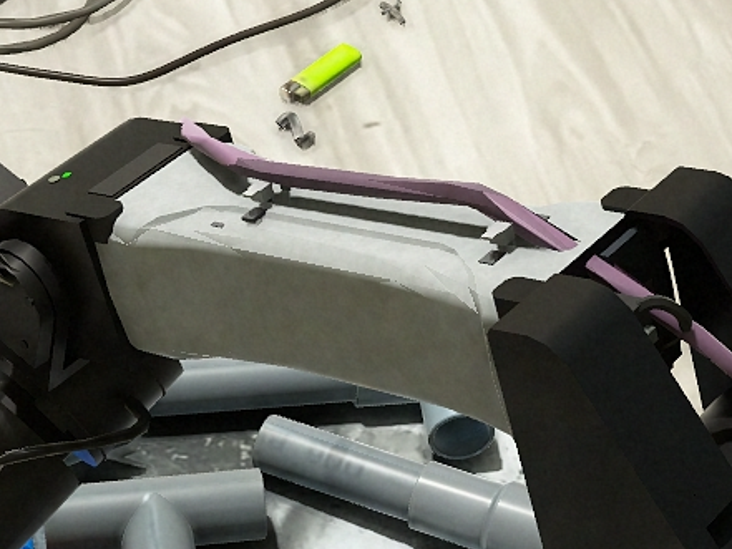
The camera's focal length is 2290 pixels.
The gray pipe at pixel (307, 461) — depth? In feet, please.
3.5
distance camera the point at (531, 329)
In feet, please.
2.0
How far from the camera would you say the point at (553, 2) is? In feet, please.
6.2
Please verify whether the lens is less than 4.8 ft from the point at (555, 292). Answer yes or no.
yes
